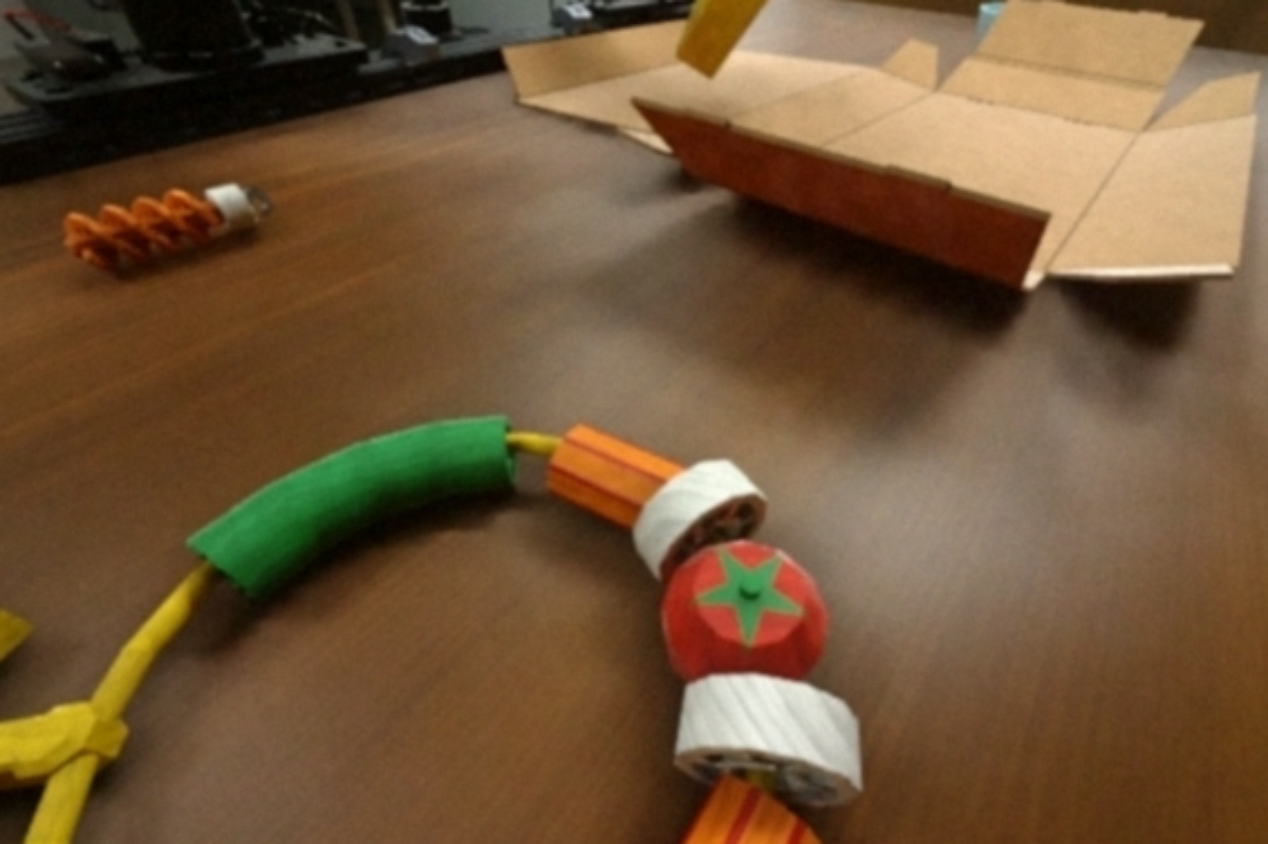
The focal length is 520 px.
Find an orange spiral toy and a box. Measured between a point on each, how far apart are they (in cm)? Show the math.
Orange spiral toy: pixel (84, 245), depth ~ 21.9 cm
Box: pixel (1078, 79), depth ~ 48.4 cm
Difference across the image ~ 67.6 cm
Depth difference = 48.4 - 21.9 = 26.5 cm
Straight-line distance = sqrt(difference across the image**2 + depth difference**2) = sqrt(67.6**2 + 26.5**2) = 72.6 cm
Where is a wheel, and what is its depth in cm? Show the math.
Position in the image: (664, 527)
Edge pixels: (637, 548), (754, 486)
Size in the image = sqrt((754 - 637)**2 + (548 - 486)**2) = 132 px
True size ~ 3.2 cm
Distance = focal length * true size / size in the image = 520 * 3.2 / 132 = 12.6 cm
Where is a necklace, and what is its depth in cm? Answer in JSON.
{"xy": [68, 766], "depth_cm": 9.5}
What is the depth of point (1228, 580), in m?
0.146
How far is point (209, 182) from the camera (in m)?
0.301
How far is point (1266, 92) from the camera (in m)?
0.578
